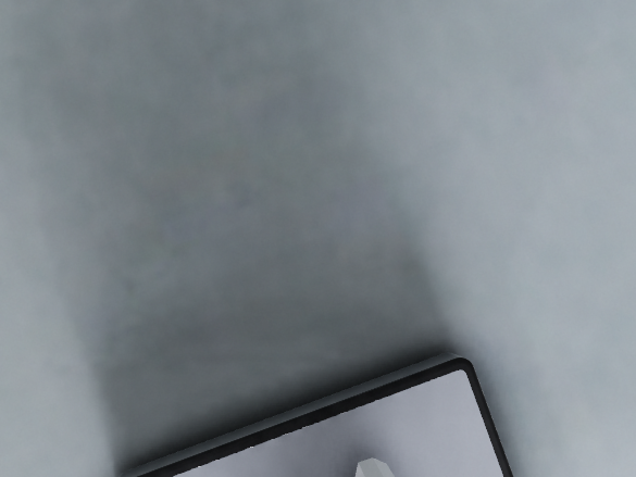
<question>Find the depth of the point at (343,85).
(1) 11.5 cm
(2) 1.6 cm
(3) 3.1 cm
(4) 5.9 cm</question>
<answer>1</answer>
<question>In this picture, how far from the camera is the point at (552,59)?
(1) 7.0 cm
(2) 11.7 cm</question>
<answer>2</answer>
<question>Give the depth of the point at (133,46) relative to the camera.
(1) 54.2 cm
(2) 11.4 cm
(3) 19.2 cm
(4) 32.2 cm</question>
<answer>2</answer>
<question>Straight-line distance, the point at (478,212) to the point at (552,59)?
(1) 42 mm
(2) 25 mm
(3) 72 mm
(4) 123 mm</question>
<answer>2</answer>
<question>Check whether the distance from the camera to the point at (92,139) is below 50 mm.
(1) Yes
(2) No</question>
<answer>2</answer>
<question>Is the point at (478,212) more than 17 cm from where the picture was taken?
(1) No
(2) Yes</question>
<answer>1</answer>
